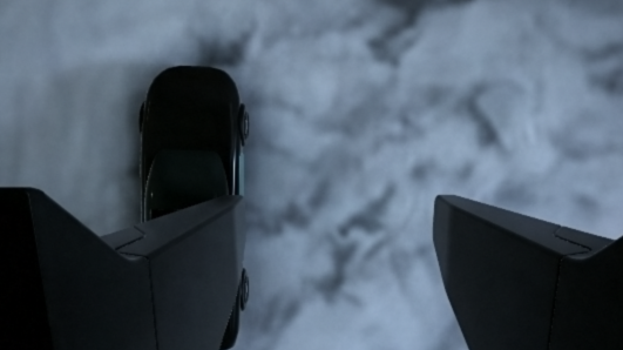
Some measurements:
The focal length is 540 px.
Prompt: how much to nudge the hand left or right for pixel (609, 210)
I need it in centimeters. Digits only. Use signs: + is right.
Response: 7.4

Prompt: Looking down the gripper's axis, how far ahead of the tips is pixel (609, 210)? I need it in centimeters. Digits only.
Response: 2.6

